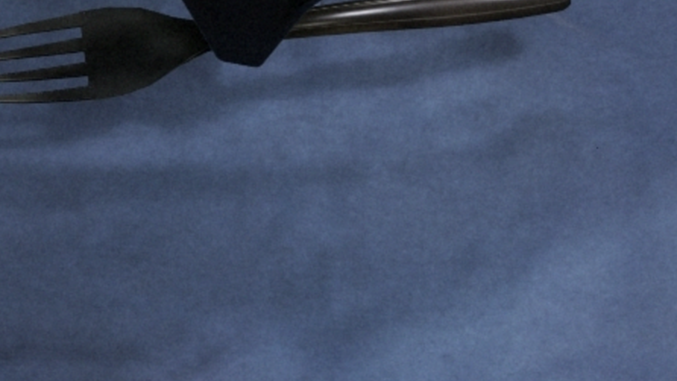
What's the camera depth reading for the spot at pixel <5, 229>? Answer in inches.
43.0 inches
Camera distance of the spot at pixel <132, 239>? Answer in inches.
43.0 inches
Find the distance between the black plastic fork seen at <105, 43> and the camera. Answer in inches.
42.9 inches
